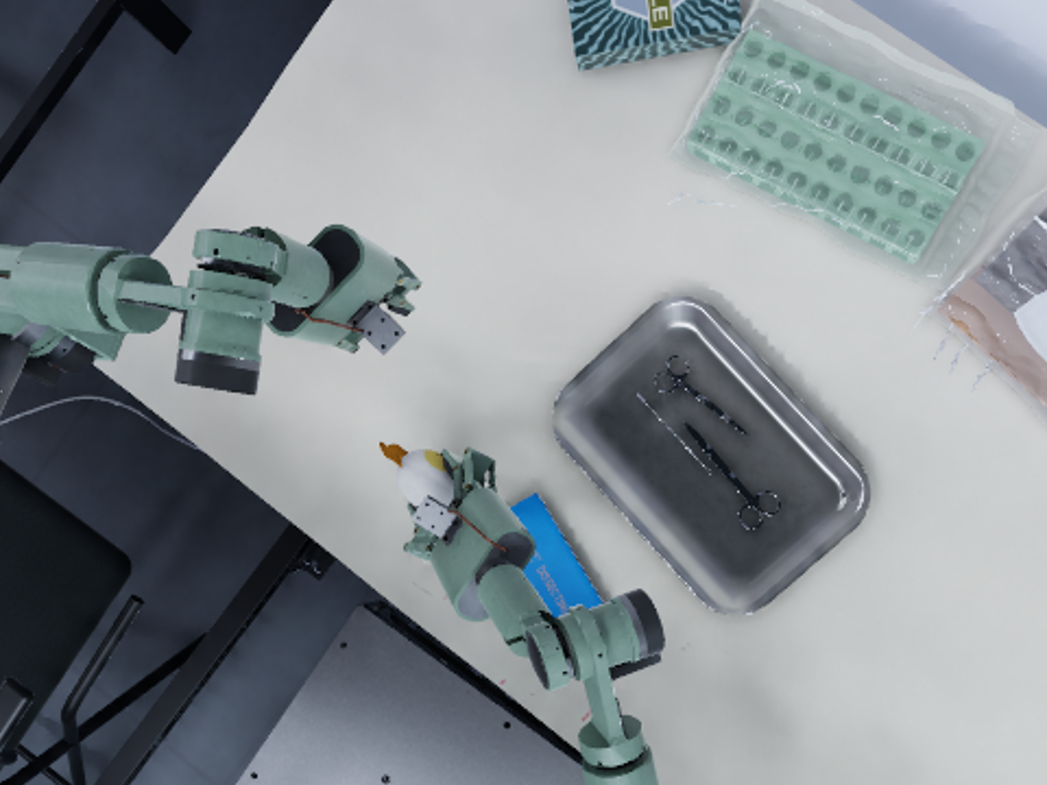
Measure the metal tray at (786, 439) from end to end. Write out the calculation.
Physical size: about 30.9 cm
Edges: (608, 345), (812, 566)
Apparent size = sqrt((812 - 608)^2 + (566 - 345)^2) = 301 px
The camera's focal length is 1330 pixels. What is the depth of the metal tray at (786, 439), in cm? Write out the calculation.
Depth = focal length * physical size / apparent size = 1330 * 30.9 / 301 = 136.5 cm
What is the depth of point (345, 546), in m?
1.468
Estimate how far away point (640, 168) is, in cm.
140.5
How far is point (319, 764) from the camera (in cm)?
186.3
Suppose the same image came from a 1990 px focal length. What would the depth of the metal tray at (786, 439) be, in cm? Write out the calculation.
Depth = focal length * physical size / apparent size = 1990 * 30.9 / 301 = 204.3 cm
